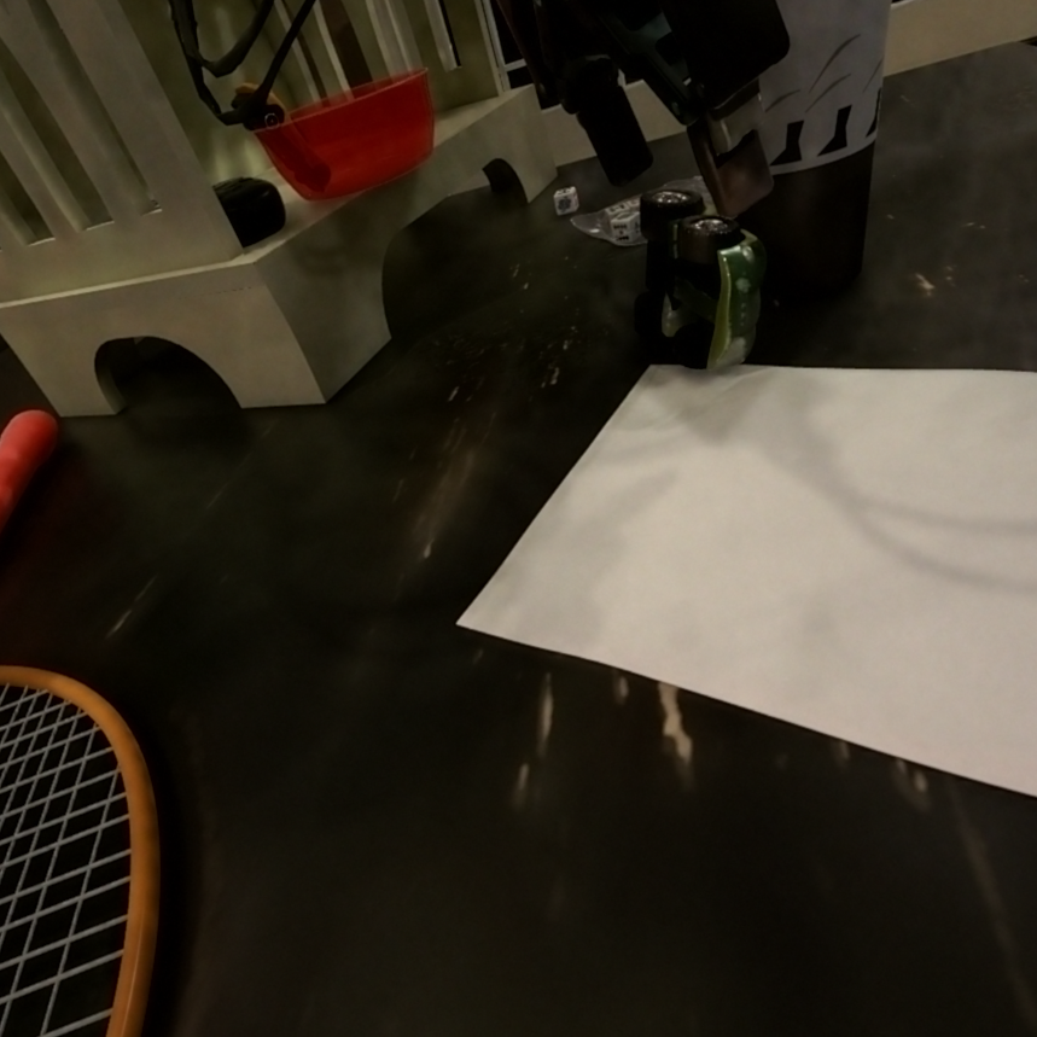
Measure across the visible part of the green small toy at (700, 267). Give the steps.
Actual span: about 7.8 cm
Opposite edges: (695, 369), (704, 202)
Apparent span = sqrt((704 - 695)^2 + (369 - 202)^2) = 167 px
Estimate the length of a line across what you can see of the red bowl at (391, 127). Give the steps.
Actual span: about 10.3 cm
Opposite edges: (275, 167), (433, 114)
Apparent span = sqrt((433 - 275)^2 + (167 - 114)^2) = 167 px
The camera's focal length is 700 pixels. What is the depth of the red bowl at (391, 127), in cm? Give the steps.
Distance = focal length * actual span / apparent span = 700 * 10.3 / 167 = 43.2 cm
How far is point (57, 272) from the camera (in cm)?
43.8
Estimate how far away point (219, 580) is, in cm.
29.0
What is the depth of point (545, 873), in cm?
15.8
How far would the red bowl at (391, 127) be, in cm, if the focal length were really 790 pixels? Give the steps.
Distance = focal length * actual span / apparent span = 790 * 10.3 / 167 = 48.7 cm
